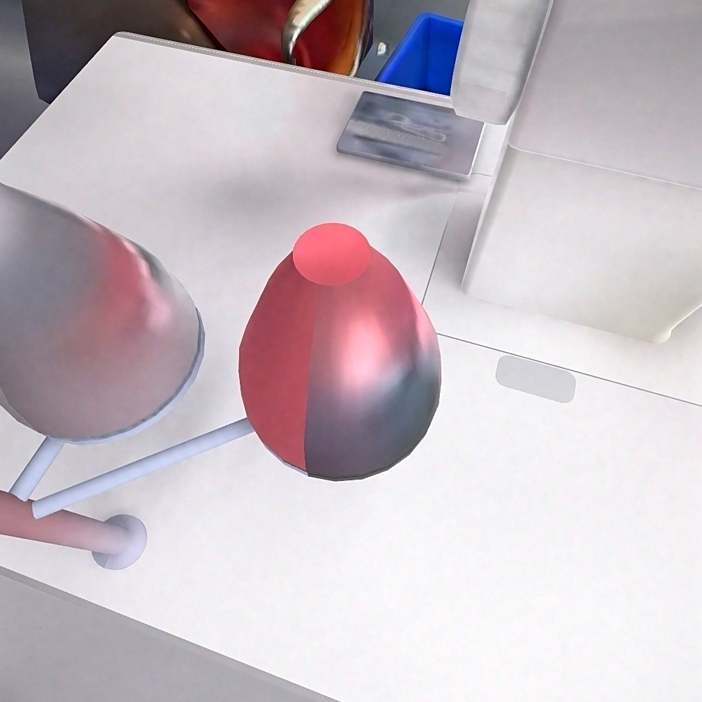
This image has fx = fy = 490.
[request] How much distance separates the camera from the flat grey slab at pixel (450,136)? Tell me briefly.
[reply] About 45.7 cm.
[request] whats closer to the camera the spot at (143,83) or the red grey cone at pixel (365,376)
Answer in a sentence.
[reply] The closer one is the red grey cone at pixel (365,376).
[request] What distance is the spot at (73,66) from the camera at? Answer in a sentence.
[reply] That's 88.4 cm.
[request] I'd like the distance from the camera to the spot at (554,537). Tell me briefly.
[reply] Close to 30.4 cm.
[request] Let me know the depth of the spot at (542,481). Tell me briefly.
[reply] Roughly 31.9 cm from the viewpoint.
[request] At what distance from the camera does the spot at (330,185) appear? Answer in a sentence.
[reply] It's about 44.0 cm away.
